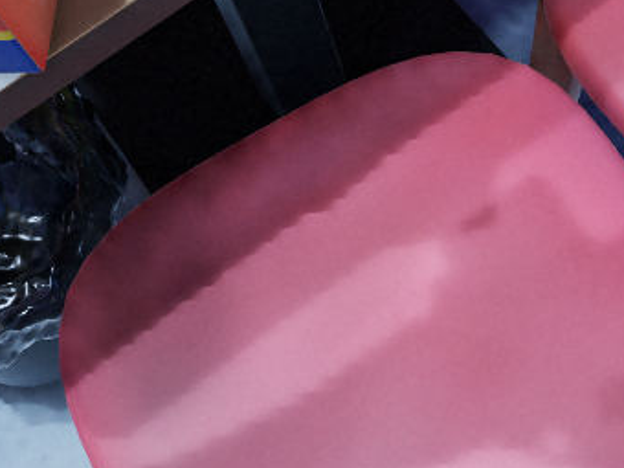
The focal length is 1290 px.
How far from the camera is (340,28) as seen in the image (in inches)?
53.71

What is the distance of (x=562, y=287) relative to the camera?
2.567 feet

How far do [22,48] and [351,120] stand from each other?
0.354 metres

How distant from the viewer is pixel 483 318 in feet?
2.572

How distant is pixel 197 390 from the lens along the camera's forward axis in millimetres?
803

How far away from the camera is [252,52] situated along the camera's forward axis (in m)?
1.175

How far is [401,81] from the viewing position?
0.859 meters

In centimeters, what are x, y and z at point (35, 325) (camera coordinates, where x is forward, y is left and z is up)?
(108.0, 22.7, -7.5)

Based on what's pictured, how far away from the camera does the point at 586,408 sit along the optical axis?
0.753 meters

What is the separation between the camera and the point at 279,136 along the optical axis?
0.861 metres

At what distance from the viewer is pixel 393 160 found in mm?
835

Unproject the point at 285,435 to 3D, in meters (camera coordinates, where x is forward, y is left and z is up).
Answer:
(0.782, 0.016, -0.122)

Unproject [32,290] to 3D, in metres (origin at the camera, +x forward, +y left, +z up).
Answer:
(1.313, 0.280, -0.057)
